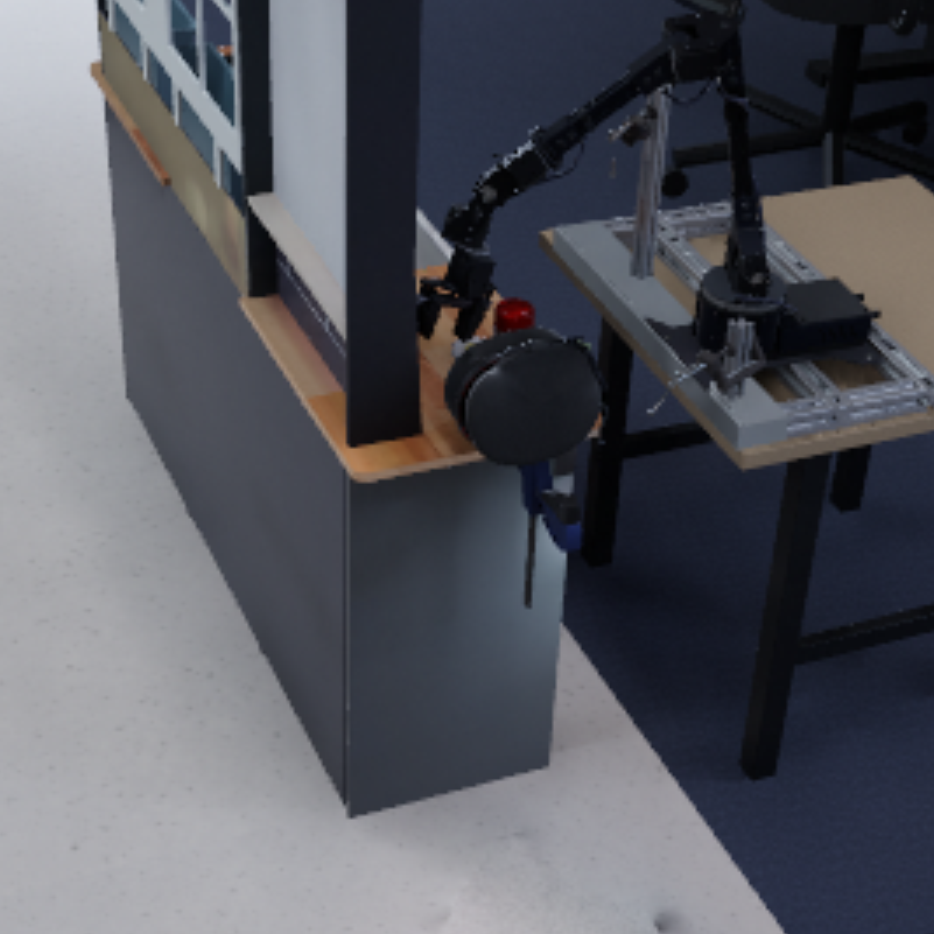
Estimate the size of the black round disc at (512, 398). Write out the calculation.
Actual size: about 16.8 cm
Endpoints: (445, 398), (605, 398)
Apparent size = 605 - 445 = 160 px
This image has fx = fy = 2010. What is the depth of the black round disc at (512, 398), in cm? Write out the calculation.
Distance from the camera = focal length * actual size / apparent size = 2010 * 16.8 / 160 = 211.1 cm
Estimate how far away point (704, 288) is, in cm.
222.6
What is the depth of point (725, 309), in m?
2.210
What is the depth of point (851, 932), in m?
2.329
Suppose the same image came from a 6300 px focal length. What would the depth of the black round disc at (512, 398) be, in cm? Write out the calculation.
Distance from the camera = focal length * actual size / apparent size = 6300 * 16.8 / 160 = 661.5 cm
